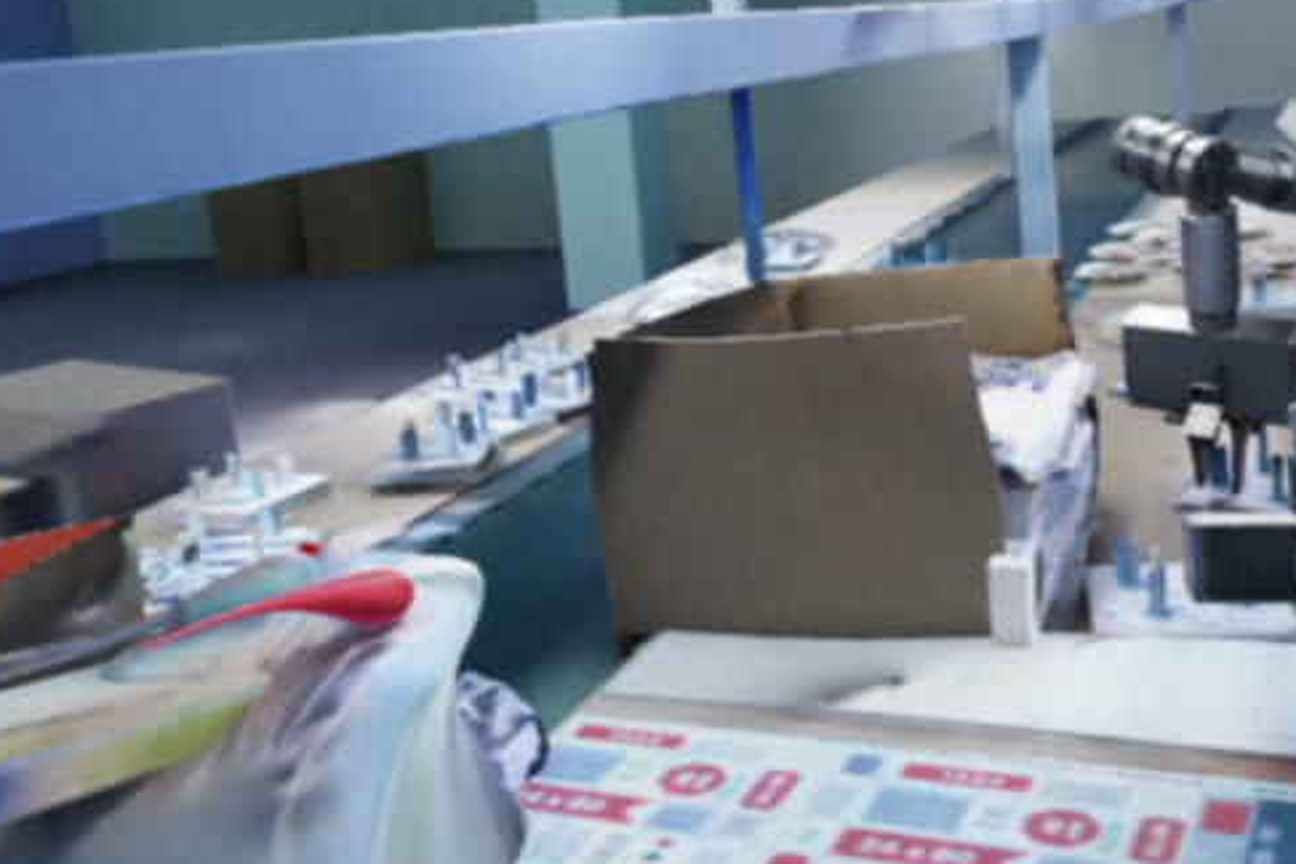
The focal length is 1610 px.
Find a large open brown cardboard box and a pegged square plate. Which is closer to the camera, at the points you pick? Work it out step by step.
Large open brown cardboard box: at (804, 409), depth ≈ 117.0 cm
Pegged square plate: at (441, 452), depth ≈ 189.8 cm
Comparison: 117.0 < 189.8
Answer: large open brown cardboard box
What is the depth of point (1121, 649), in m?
1.130
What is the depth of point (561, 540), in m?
1.616
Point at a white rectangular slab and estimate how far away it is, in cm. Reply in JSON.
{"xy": [982, 684], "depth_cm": 108.9}
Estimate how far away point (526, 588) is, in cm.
148.5
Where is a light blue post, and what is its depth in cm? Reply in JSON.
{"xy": [1038, 172], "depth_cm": 233.2}
